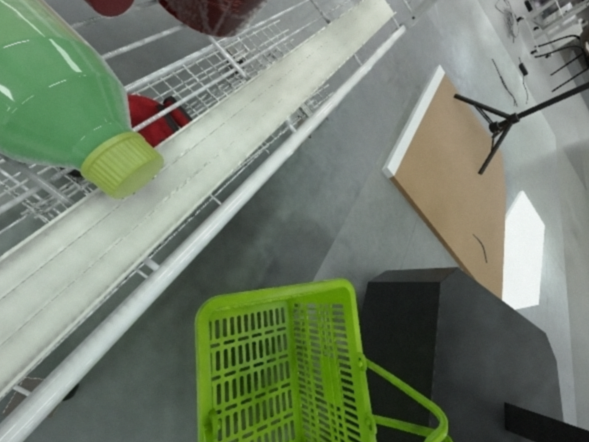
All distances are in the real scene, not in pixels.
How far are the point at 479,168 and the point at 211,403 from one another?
1.563 meters

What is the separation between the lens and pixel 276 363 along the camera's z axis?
0.500 meters

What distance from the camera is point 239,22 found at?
190 millimetres

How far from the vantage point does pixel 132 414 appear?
415 mm

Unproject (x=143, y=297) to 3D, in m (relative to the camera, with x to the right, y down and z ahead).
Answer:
(-0.084, 0.042, 0.140)

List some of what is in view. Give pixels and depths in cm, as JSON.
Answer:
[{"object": "white grooved strip", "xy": [16, 339], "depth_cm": 11.1}, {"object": "wire rack", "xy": [48, 395], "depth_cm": 11.6}, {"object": "green basket", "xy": [279, 294], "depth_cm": 34.7}]

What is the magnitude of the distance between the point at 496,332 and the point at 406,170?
22.99 inches

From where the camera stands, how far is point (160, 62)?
55.6 centimetres

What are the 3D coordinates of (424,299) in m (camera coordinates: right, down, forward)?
(0.282, 0.168, 0.516)

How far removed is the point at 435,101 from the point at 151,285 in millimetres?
1451

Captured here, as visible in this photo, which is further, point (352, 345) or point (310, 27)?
point (310, 27)

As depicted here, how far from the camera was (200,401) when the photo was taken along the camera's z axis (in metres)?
0.272

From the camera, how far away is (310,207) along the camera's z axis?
0.681 m

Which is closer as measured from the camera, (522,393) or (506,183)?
(522,393)

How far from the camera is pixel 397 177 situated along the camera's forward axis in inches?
34.67

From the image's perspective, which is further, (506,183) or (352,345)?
(506,183)

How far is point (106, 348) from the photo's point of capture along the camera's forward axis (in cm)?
13.0

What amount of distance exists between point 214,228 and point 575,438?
735 mm
